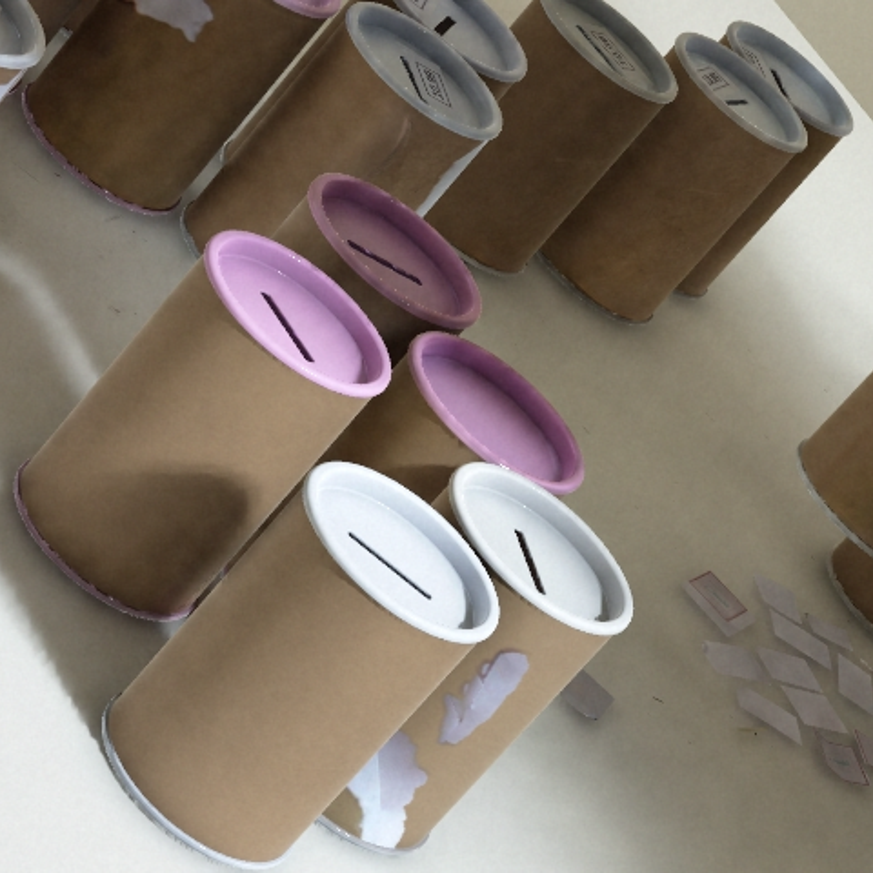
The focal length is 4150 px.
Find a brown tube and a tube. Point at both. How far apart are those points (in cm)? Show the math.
Brown tube: pixel (193, 501), depth: about 130.5 cm
Tube: pixel (253, 673), depth: about 122.5 cm
Offset in the image plane: about 5.5 cm
Depth offset = 130.5 - 122.5 = 8.0 cm
Straight-line distance = sqrt(offset in the image plane^2 + depth offset^2) = sqrt(5.5^2 + 8.0^2) = 9.7 cm
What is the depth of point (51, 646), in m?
1.281
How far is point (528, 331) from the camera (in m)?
1.723
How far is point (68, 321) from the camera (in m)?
1.452
